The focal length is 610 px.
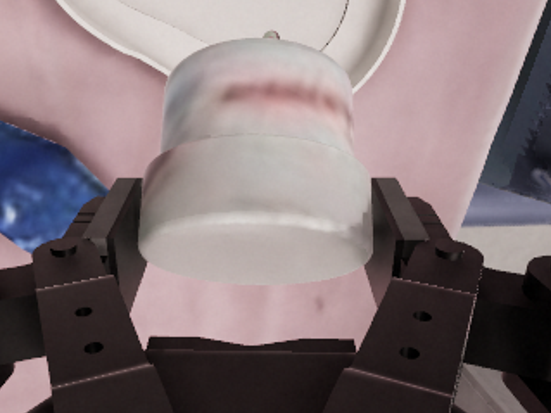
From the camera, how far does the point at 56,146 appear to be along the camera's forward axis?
0.272 m

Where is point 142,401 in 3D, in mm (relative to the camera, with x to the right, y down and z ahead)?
(-15, 21, 64)

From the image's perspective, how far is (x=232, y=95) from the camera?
0.133 m

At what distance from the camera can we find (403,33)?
0.310m

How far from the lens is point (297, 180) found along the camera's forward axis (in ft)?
0.405

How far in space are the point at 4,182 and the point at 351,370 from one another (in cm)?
23.7

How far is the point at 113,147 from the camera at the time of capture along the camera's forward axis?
29.2 cm

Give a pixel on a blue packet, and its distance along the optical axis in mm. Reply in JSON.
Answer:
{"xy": [40, 171], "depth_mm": 267}

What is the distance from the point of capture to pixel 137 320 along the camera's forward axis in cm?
34.8

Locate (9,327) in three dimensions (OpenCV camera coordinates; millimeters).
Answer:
(-50, 23, 106)

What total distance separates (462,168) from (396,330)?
297 mm

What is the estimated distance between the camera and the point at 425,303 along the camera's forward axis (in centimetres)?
8.8

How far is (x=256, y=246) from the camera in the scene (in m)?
0.134
